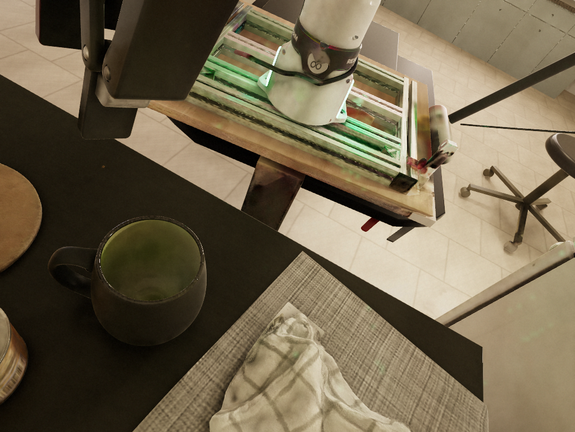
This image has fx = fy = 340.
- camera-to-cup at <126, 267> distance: 36.7 cm
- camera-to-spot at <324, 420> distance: 29.9 cm
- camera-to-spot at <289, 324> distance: 38.6 cm
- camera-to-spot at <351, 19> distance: 51.0 cm
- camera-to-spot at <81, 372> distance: 32.2 cm
